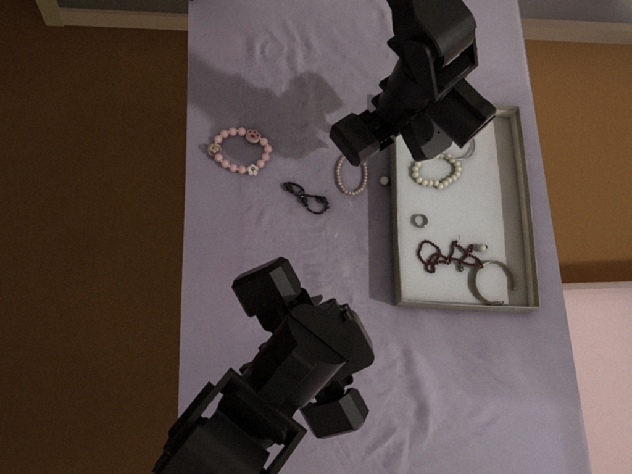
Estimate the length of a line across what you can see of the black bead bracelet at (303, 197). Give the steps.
Actual span: about 7.0 cm
Opposite edges: (285, 189), (327, 209)
Apparent span = sqrt((327 - 285)^2 + (209 - 189)^2) = 47 px
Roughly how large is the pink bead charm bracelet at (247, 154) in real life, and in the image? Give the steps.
Actual span: about 8.3 cm
Opposite edges: (220, 133), (262, 167)
Apparent span = sqrt((262 - 220)^2 + (167 - 133)^2) = 54 px
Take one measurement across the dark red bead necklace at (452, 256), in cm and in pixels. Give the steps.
Actual span: about 9.3 cm
Opposite edges: (418, 256), (476, 256)
Apparent span = 476 - 418 = 58 px
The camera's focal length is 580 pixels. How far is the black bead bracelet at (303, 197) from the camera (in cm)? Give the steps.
Depth = focal length * actual span / apparent span = 580 * 7.0 / 47 = 86.4 cm
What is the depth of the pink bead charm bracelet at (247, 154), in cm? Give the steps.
Depth = focal length * actual span / apparent span = 580 * 8.3 / 54 = 89.1 cm
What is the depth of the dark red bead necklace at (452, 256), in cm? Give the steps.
Depth = focal length * actual span / apparent span = 580 * 9.3 / 58 = 93.0 cm
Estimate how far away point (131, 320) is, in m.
1.53
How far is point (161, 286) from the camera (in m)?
1.57
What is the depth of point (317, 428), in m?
0.58
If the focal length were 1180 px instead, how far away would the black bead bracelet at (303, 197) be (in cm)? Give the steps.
Depth = focal length * actual span / apparent span = 1180 * 7.0 / 47 = 175.7 cm
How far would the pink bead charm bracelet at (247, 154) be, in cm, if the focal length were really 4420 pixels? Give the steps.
Depth = focal length * actual span / apparent span = 4420 * 8.3 / 54 = 679.4 cm
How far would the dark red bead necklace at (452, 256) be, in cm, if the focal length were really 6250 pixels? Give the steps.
Depth = focal length * actual span / apparent span = 6250 * 9.3 / 58 = 1002.2 cm
